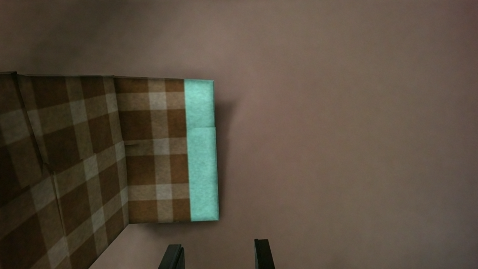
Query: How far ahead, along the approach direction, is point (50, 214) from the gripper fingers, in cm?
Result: 1.9 centimeters
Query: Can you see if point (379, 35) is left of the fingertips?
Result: no
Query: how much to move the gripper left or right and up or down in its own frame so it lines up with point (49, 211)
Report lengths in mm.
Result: left by 97 millimeters / up by 21 millimeters
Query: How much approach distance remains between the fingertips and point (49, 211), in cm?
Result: 1.8 centimeters
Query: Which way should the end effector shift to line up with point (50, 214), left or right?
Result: left
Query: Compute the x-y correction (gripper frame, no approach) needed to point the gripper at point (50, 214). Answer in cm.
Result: left by 9.7 centimeters / up by 2.0 centimeters
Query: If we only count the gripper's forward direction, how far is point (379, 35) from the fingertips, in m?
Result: 0.124 meters
